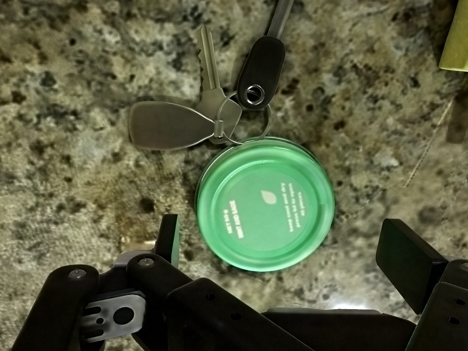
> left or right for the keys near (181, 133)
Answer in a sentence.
The answer is left.
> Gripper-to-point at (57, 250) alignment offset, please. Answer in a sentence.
That's 117 millimetres left and 31 millimetres down.
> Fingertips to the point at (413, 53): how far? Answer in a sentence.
That's about 104 millimetres.
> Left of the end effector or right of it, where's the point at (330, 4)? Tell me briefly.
right
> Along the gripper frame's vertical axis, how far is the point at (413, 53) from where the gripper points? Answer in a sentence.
Go 74 millimetres up.
